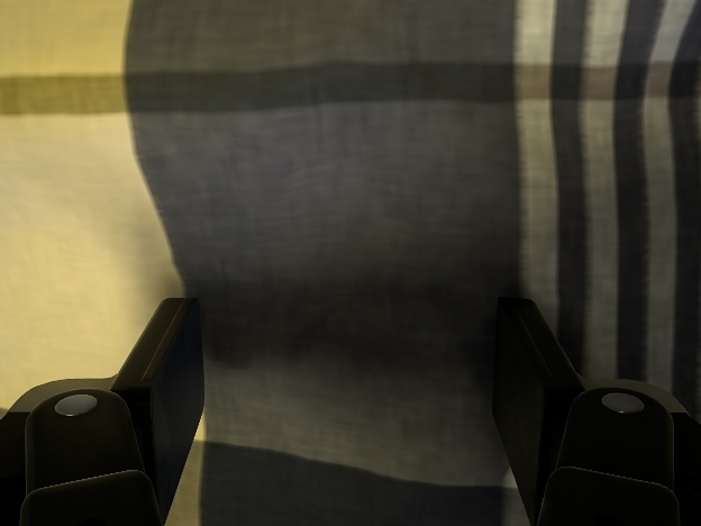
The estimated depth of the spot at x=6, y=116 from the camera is 13.1 cm.
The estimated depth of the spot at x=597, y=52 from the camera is 13.2 cm.
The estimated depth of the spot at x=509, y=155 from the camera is 13.0 cm.
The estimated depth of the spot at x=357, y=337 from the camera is 14.5 cm.
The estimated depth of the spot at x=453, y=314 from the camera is 13.9 cm.
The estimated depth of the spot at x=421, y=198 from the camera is 13.4 cm.
